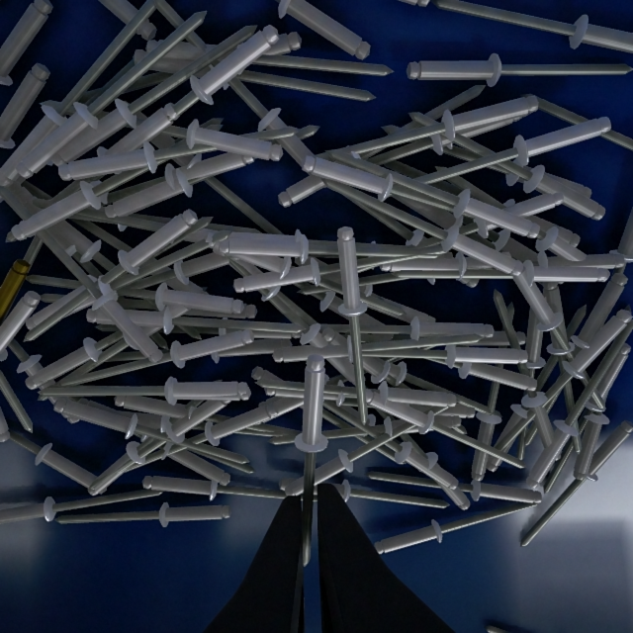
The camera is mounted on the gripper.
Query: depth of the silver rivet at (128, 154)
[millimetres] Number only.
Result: 109
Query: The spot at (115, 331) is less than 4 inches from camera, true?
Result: No
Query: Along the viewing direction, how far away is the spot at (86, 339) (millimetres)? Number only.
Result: 127
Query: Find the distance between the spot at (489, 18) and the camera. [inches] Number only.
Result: 4.4
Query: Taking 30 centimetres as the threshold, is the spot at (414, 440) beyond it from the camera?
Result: No
